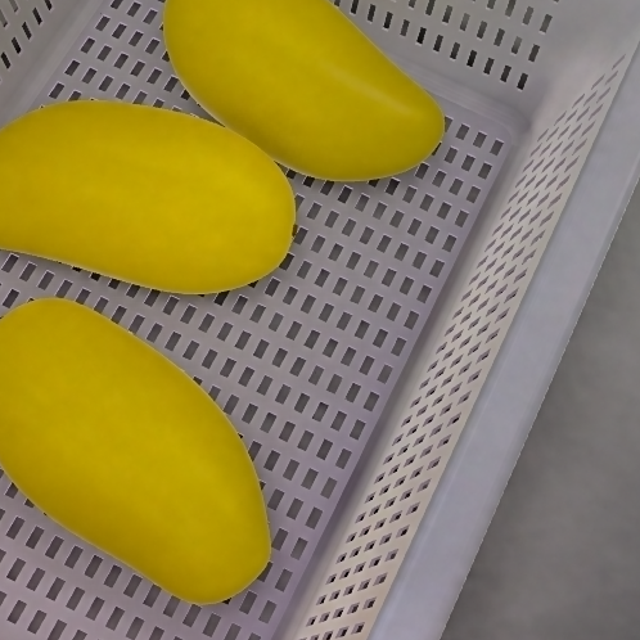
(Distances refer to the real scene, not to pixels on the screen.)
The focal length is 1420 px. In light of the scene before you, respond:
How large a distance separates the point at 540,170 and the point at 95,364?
174 millimetres

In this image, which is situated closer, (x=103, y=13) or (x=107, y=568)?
(x=107, y=568)

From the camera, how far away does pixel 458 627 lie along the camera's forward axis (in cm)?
50.0

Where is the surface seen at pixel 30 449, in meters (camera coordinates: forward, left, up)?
(0.462, 0.092, -0.041)

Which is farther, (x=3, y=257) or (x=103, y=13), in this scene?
(x=103, y=13)

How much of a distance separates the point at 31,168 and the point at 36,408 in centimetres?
8.7

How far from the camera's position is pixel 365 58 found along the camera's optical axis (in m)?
0.520

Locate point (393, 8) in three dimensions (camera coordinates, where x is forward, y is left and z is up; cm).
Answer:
(55.3, -2.9, 12.3)

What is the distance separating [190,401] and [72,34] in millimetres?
182

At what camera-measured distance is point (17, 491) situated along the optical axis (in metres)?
0.508

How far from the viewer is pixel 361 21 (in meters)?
0.567

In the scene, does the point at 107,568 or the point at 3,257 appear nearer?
the point at 107,568

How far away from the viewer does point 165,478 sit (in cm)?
45.5

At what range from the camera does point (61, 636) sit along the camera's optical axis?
48.7 cm

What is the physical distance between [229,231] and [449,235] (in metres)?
0.103

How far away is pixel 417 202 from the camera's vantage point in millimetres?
554

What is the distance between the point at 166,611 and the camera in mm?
496
